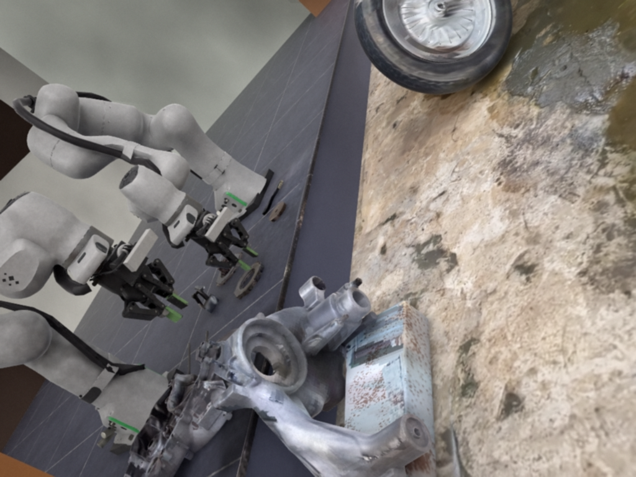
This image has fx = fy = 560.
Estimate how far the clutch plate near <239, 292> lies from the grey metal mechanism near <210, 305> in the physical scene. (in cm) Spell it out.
Fifteen centimetres
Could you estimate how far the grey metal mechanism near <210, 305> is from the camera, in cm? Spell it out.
One hundred forty-seven centimetres
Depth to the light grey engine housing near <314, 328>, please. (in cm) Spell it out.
Ninety-nine centimetres
